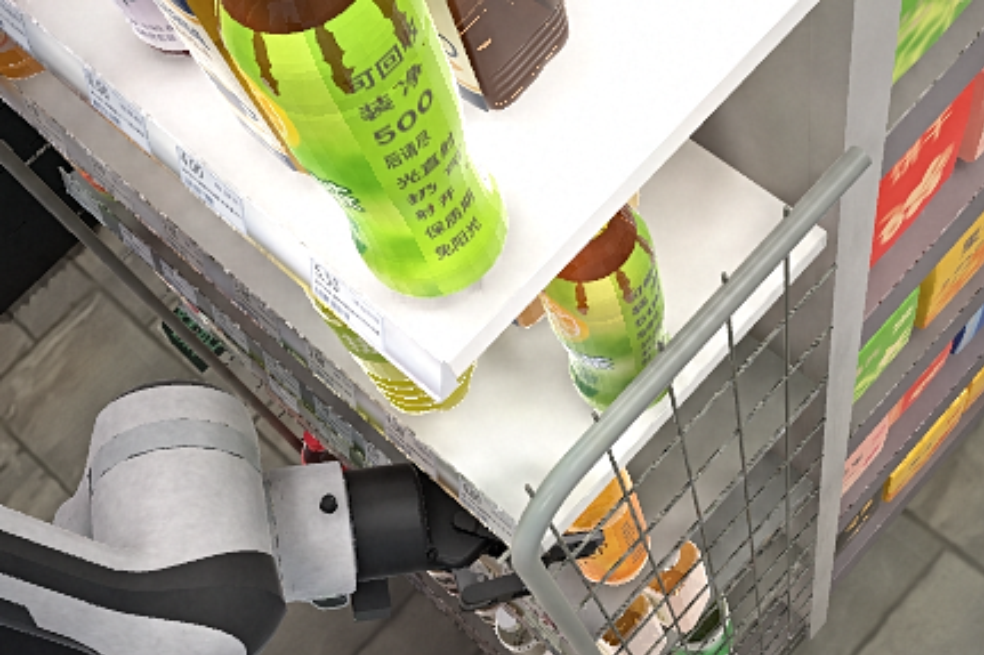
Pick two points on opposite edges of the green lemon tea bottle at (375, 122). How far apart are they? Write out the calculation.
True size ~ 6.2 cm
Opposite edges: (304, 168), (454, 72)
Size in the image = sqrt((454 - 304)**2 + (168 - 72)**2) = 178 px
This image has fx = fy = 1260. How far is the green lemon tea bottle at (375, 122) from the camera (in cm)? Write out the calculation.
Distance = focal length * true size / size in the image = 1260 * 6.2 / 178 = 43.9 cm
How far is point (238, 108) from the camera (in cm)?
53.2
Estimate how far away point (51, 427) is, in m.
2.301
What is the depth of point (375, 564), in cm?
81.9
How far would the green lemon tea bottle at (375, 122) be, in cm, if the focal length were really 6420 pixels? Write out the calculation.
Distance = focal length * true size / size in the image = 6420 * 6.2 / 178 = 223.6 cm
